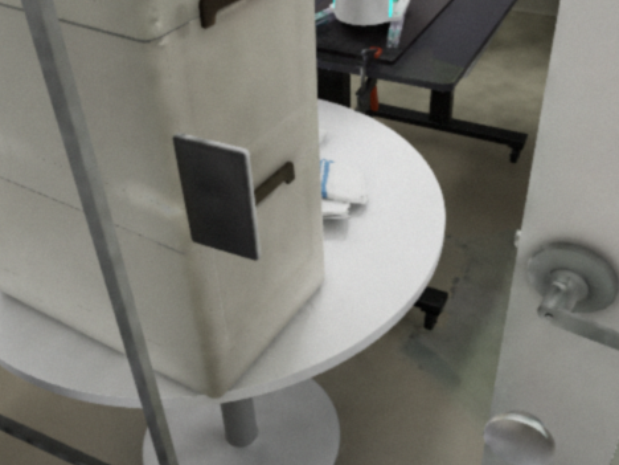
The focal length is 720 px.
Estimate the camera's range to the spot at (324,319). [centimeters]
113

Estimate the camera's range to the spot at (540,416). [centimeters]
97

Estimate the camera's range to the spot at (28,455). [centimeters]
184

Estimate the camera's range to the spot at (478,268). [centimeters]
229

